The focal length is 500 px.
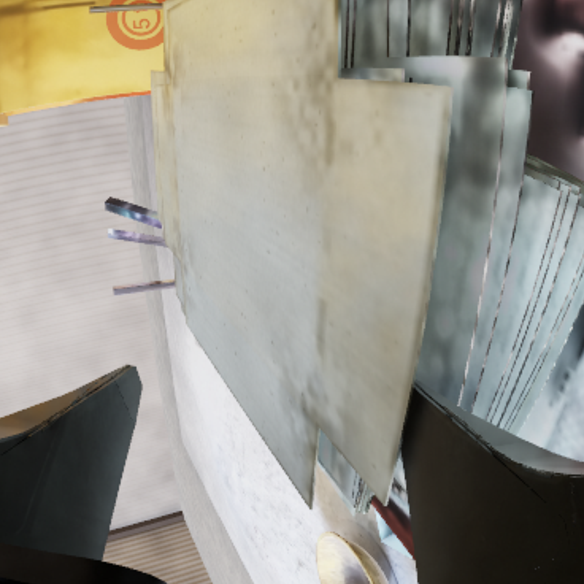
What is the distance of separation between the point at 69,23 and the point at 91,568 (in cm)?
137.6

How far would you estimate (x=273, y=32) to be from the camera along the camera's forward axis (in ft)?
0.511

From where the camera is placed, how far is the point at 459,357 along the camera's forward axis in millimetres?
128

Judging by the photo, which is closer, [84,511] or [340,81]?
[84,511]

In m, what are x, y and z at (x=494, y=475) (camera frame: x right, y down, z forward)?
(0.037, 0.032, 0.081)

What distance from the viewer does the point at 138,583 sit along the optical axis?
0.088 ft

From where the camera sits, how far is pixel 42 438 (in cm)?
8.4

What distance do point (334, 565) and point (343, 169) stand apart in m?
1.544

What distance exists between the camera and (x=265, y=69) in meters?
0.166

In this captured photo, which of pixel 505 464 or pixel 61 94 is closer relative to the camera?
pixel 505 464

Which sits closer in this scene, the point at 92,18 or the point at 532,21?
the point at 532,21

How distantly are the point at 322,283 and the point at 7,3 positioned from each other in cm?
130.8

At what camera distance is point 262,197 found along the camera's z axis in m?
0.189

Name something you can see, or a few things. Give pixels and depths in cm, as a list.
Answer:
- metal sheet (313,153): 14.9 cm

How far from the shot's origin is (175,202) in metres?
0.315

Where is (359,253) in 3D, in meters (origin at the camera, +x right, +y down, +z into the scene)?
(0.018, -0.011, 0.136)

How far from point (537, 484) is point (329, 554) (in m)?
1.537

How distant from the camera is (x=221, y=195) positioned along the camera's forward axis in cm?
23.1
